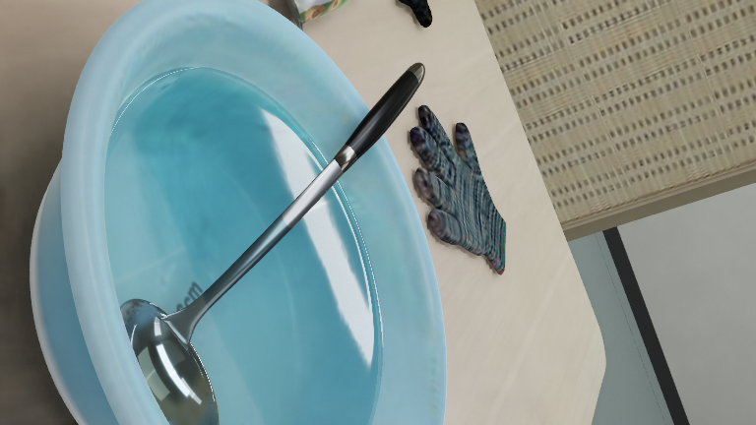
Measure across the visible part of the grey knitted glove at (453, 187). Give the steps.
Real size ~ 14.7 cm
Edges: (421, 106), (480, 255)
Size in the image = sqrt((480 - 421)**2 + (255 - 106)**2) = 160 px
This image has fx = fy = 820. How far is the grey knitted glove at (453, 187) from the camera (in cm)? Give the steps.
Distance from the camera = focal length * real size / size in the image = 820 * 14.7 / 160 = 75.3 cm
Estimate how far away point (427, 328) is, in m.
0.459
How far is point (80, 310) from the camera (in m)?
0.252
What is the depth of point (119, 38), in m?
0.298
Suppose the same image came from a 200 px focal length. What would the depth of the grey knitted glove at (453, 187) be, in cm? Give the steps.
Distance from the camera = focal length * real size / size in the image = 200 * 14.7 / 160 = 18.4 cm
